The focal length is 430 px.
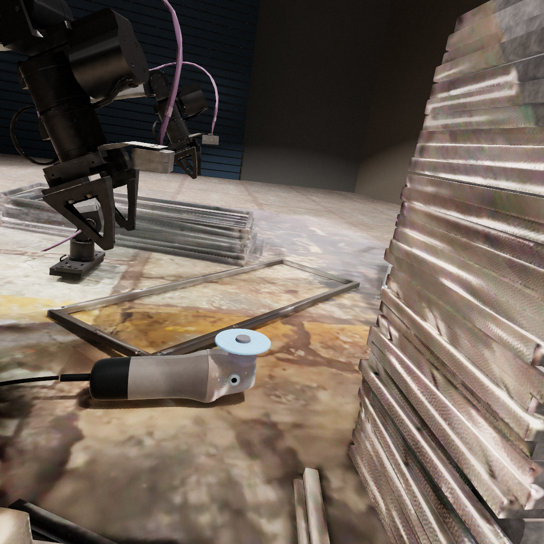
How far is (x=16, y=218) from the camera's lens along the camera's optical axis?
157.0 centimetres

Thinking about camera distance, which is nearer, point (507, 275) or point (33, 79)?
point (507, 275)

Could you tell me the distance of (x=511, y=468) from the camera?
335 mm

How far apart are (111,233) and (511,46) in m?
0.419

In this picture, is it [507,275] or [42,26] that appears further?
[42,26]

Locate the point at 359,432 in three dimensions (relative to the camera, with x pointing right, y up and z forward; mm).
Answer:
(125, -230, 623)

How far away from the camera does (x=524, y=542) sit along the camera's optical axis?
32.4 centimetres

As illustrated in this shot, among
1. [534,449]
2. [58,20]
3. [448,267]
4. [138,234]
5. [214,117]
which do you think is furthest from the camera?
[138,234]

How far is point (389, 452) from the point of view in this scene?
1.677 ft

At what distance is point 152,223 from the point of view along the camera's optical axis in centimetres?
152.4

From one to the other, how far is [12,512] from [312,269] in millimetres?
1311

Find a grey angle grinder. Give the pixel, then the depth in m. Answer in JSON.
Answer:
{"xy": [217, 375], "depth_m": 0.680}

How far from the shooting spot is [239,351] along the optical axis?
668 mm

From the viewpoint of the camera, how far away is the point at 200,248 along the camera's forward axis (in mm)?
1533

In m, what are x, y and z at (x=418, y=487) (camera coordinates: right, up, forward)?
(0.151, -0.222, 0.449)

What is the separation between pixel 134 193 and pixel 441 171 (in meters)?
0.372

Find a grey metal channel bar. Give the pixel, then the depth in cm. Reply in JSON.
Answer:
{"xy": [315, 532], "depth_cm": 47.9}

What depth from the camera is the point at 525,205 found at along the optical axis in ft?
1.086

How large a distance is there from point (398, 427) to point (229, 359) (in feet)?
0.953
